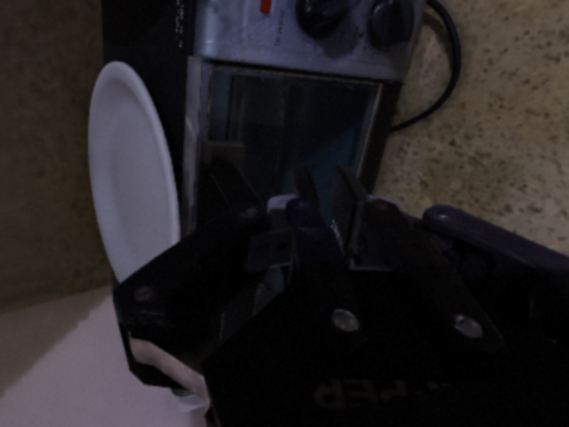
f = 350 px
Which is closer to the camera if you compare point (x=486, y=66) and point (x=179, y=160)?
point (x=179, y=160)
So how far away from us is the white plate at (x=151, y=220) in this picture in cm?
about 29.7 centimeters
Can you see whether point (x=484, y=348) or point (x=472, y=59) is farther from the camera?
point (x=472, y=59)
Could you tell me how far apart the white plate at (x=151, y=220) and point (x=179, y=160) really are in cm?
about 8.1 centimeters
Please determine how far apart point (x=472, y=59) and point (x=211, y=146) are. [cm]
about 22.6 centimeters
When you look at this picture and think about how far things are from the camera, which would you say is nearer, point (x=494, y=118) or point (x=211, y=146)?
point (x=211, y=146)
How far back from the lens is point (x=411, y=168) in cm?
about 35.6 centimeters
